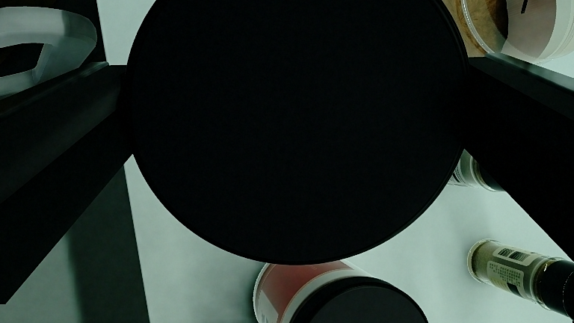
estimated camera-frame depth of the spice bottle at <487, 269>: 365mm
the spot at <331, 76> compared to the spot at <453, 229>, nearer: the spot at <331, 76>
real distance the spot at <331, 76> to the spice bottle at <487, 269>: 326mm
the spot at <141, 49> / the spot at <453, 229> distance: 352mm
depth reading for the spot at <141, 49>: 99mm
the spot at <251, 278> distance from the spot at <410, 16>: 282mm
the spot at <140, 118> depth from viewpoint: 106mm
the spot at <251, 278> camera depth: 343mm
